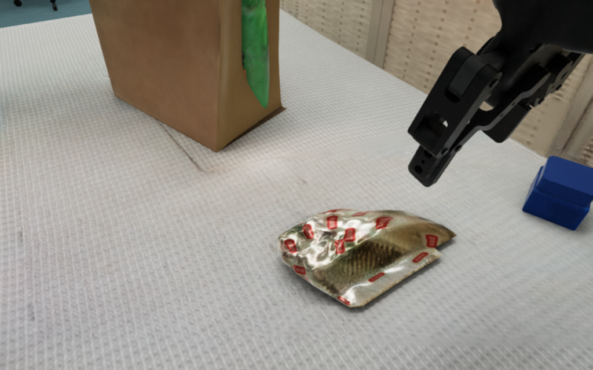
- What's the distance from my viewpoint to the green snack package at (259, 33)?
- ~58.7 cm.
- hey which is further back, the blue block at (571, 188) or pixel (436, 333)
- The blue block at (571, 188).
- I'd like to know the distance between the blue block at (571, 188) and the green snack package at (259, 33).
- ~46.3 cm.
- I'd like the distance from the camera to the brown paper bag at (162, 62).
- ~59.6 cm.
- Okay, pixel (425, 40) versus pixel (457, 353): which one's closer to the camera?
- Pixel (457, 353).
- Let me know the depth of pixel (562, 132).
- ~72.1 cm.
